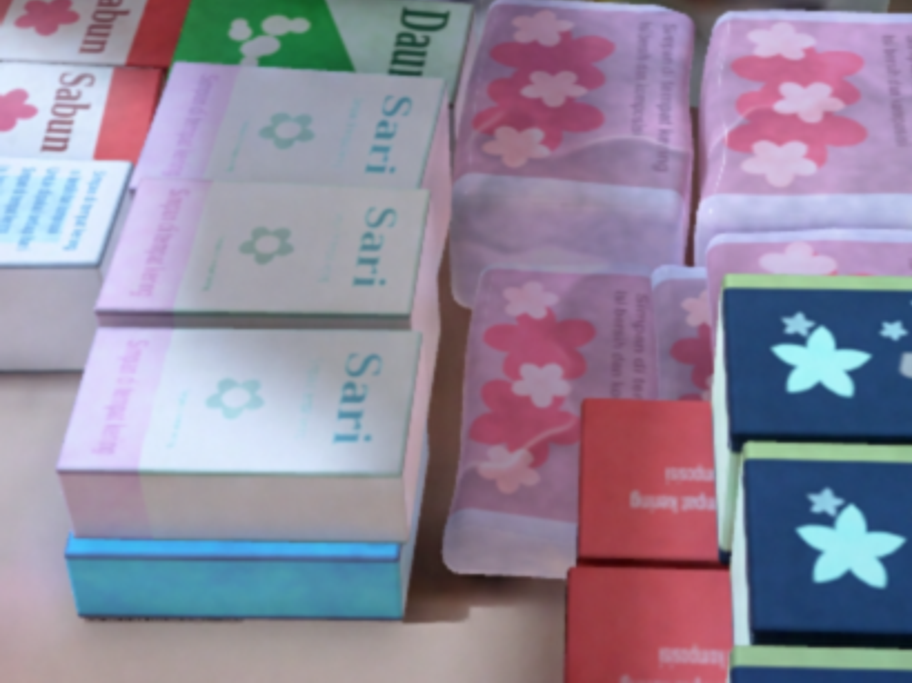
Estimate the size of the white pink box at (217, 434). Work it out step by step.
True size ≈ 8.6 cm
Edge pixels: (67, 432), (422, 437)
Apparent size = √((422 − 67)² + (437 − 432)²) = 355 px
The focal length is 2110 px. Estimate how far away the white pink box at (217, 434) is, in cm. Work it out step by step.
Distance = focal length × true size ÷ apparent size = 2110 × 8.6 ÷ 355 = 51.1 cm
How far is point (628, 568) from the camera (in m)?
0.416
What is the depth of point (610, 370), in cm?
57.4
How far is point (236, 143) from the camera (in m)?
0.592
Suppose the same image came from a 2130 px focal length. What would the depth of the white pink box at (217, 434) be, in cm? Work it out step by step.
Distance = focal length × true size ÷ apparent size = 2130 × 8.6 ÷ 355 = 51.6 cm
